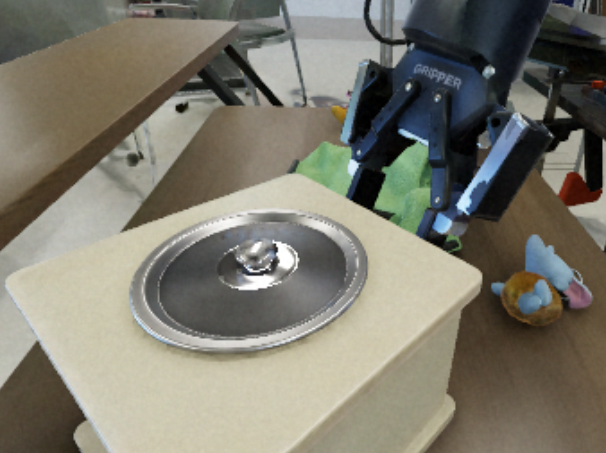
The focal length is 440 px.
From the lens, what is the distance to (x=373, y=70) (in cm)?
27.9

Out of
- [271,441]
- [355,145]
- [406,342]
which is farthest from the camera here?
[355,145]

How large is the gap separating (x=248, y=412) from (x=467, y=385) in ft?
0.57

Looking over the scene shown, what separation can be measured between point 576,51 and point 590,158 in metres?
0.44

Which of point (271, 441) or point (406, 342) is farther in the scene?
point (406, 342)

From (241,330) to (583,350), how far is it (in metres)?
0.25

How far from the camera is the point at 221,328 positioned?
18.8 centimetres

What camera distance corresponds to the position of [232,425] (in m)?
0.15

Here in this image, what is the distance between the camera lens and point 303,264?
21.1cm

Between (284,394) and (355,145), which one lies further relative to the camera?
(355,145)

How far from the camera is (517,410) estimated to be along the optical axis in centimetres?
25.2

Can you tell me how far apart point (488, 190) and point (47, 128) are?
11.06 inches

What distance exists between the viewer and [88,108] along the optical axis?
0.36 meters

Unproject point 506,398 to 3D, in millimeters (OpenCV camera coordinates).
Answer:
(134, 109, 260)

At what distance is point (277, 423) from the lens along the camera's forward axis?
0.499 feet

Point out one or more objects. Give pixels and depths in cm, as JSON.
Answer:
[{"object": "blue brown plush toy", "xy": [545, 274], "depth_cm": 30.8}, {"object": "steel pot lid", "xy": [268, 267], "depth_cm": 21.0}]

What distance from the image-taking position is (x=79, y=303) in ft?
0.69

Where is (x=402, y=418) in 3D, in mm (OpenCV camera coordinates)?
(54, 93, 216)
